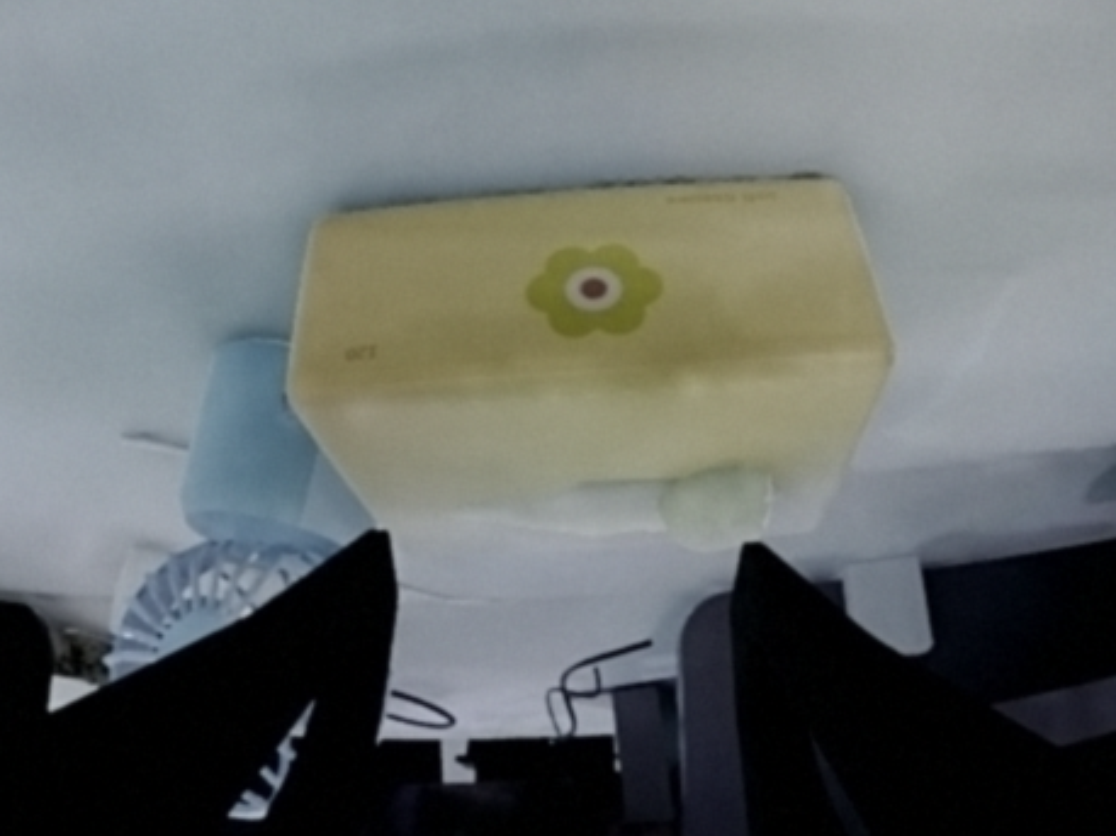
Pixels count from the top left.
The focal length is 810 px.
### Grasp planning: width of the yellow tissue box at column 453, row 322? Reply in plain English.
Something like 0.125 meters.

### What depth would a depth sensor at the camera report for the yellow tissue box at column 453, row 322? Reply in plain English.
0.163 meters, roughly.

